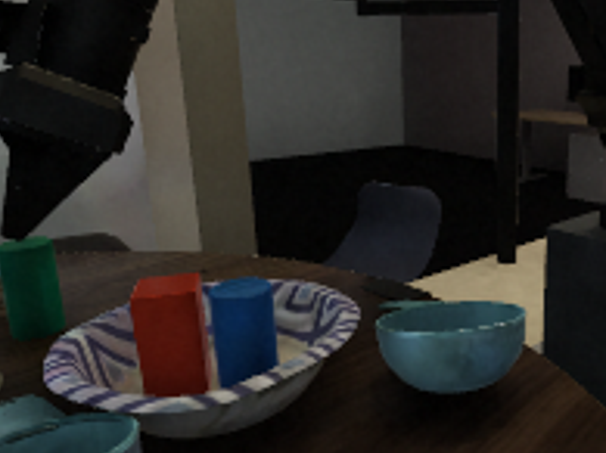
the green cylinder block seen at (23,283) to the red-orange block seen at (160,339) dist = 0.148m
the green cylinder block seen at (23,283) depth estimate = 0.428m
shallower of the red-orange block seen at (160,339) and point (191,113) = the red-orange block seen at (160,339)
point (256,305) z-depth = 0.300m
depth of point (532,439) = 0.256m
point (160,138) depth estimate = 2.086m
